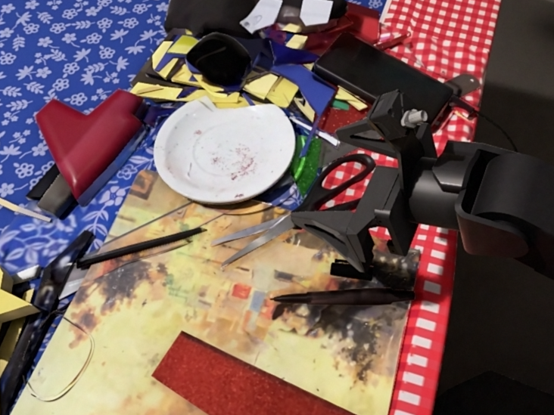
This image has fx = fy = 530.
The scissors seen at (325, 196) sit 22.4 in from the camera.
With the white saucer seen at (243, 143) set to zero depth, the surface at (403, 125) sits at -9.7 in.
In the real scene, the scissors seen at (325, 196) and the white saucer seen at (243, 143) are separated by 4.6 in, point to point.
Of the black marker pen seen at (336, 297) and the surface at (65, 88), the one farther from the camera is the surface at (65, 88).
